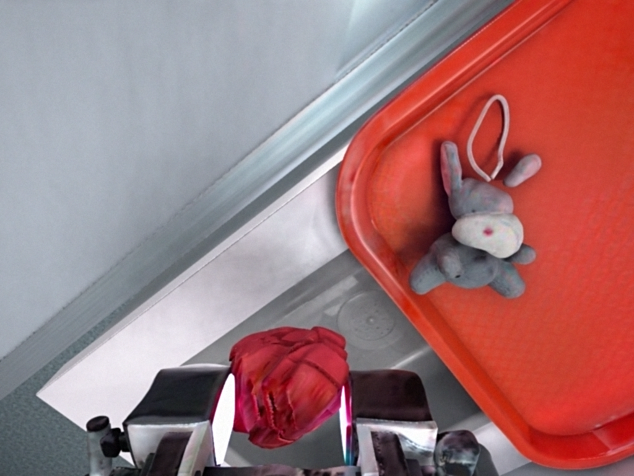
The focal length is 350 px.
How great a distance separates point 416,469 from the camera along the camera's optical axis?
0.103 metres

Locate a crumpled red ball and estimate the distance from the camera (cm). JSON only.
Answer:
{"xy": [291, 393], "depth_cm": 11.9}

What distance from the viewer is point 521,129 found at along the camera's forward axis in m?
0.183

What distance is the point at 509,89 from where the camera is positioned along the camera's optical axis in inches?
6.93

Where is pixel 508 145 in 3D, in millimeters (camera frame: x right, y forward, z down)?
(101, 186, -49)

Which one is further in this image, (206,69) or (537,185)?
(537,185)

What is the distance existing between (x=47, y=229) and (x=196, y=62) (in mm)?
128

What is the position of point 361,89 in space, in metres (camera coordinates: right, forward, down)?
(0.021, 0.167, -0.070)

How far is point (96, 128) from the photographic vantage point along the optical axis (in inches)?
7.00

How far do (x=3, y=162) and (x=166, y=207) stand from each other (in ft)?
0.281

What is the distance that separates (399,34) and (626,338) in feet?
0.794

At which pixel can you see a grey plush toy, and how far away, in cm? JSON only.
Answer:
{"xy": [478, 255], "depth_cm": 17.4}

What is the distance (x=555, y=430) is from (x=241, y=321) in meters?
0.247

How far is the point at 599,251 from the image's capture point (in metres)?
0.209

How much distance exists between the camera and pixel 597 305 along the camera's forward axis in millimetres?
222

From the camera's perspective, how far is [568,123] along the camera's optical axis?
182mm

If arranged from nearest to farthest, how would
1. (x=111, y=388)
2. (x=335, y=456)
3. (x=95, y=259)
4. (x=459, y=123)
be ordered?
(x=459, y=123), (x=95, y=259), (x=111, y=388), (x=335, y=456)

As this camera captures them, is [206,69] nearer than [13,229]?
Yes

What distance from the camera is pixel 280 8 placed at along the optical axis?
0.158 m
